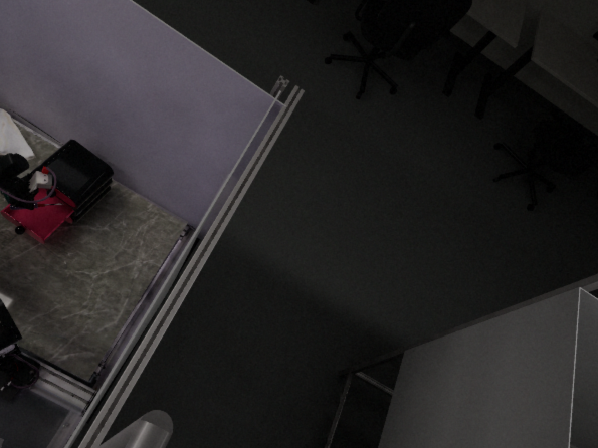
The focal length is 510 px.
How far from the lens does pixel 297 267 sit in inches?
121.93

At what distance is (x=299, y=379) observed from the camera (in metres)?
2.802

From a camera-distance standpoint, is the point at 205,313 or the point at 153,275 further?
the point at 205,313

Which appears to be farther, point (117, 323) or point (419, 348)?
point (419, 348)

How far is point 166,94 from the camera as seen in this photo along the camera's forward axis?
154.8cm

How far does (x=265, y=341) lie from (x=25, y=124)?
1.600 metres

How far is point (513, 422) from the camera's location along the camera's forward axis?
4.942 ft

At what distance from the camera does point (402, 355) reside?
239.0 centimetres

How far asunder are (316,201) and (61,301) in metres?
1.905

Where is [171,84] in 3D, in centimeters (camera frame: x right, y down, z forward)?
(-37.9, -41.3, 150.6)

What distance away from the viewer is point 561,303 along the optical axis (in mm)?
1599

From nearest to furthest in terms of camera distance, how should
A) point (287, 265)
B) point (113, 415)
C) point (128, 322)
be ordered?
1. point (113, 415)
2. point (128, 322)
3. point (287, 265)

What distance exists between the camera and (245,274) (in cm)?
293.6

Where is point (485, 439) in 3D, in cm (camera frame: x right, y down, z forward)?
(57.3, 66.1, 156.7)

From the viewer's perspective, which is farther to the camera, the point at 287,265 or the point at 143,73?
the point at 287,265

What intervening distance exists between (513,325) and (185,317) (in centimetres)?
163.9

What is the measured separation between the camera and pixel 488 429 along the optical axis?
1579 millimetres

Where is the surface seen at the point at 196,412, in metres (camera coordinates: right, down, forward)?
(-0.510, 0.935, 2.513)

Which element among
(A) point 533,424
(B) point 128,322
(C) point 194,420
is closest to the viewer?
(A) point 533,424

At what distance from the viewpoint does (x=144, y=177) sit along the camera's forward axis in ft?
6.397

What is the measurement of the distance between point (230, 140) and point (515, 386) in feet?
3.829

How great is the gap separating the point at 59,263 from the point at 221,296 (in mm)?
1125

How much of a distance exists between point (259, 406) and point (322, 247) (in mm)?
1051
